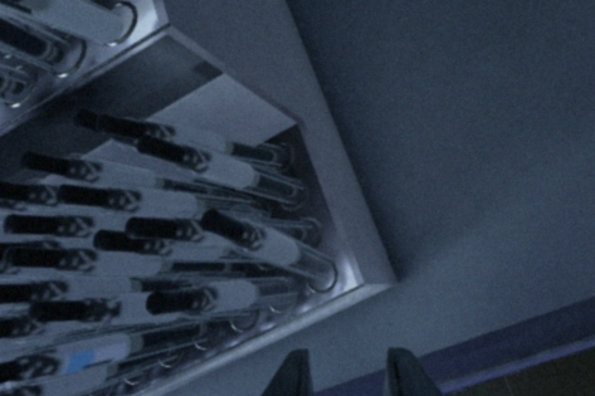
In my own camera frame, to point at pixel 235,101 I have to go up.
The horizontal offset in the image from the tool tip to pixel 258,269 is 1.4 in to the left.
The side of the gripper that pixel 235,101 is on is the left.
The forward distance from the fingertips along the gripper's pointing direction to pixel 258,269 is 4.8 in.
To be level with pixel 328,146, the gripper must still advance 6.6 in.
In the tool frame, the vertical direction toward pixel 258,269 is down.
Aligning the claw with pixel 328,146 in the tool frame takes 0.2 in to the left and 0.7 in down.
